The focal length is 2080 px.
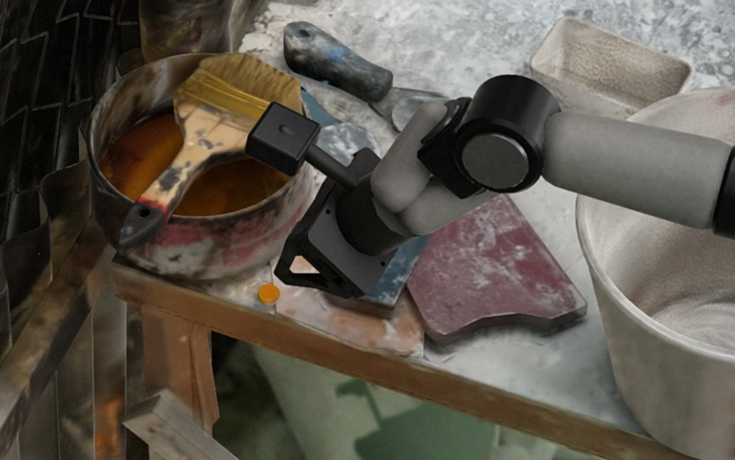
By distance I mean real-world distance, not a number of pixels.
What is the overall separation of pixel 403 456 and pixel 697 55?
55.1 centimetres

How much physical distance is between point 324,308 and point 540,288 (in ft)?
0.565

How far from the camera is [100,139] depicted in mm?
1701

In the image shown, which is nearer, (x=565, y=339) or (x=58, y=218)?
(x=565, y=339)

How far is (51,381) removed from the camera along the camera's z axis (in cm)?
188.0

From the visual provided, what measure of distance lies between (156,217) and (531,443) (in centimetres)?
81.0

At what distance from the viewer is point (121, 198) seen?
161.2cm

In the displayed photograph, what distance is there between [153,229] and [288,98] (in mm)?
166

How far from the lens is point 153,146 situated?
1733 mm

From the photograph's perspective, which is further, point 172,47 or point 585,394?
point 172,47

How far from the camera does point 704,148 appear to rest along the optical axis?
1364 millimetres

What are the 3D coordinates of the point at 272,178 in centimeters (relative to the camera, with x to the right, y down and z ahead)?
(-7.9, -4.2, 171.5)

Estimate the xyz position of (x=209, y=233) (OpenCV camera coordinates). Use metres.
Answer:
(-0.123, 0.003, 1.616)

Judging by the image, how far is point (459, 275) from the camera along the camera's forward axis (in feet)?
5.413

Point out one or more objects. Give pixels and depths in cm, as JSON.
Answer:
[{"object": "putty knife", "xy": [367, 77], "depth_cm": 177.2}, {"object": "paintbrush", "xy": [210, 118], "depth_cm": 164.5}, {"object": "dark red sheet", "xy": [508, 274], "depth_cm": 165.3}]

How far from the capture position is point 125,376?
2.142 metres

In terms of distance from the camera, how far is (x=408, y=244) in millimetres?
1670

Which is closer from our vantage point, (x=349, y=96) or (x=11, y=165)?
(x=349, y=96)
